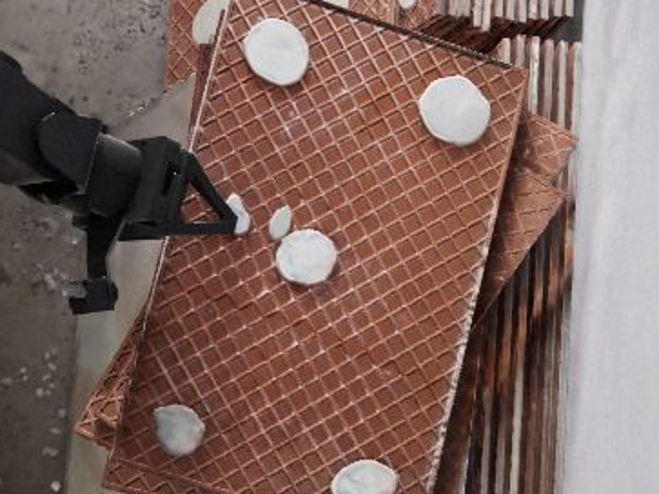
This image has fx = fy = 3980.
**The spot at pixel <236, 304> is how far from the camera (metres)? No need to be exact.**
3.0

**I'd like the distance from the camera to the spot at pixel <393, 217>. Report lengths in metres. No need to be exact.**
3.1

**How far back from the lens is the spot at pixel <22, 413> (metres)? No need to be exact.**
3.3

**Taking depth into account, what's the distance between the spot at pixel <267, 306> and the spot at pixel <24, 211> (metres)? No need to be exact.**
0.4

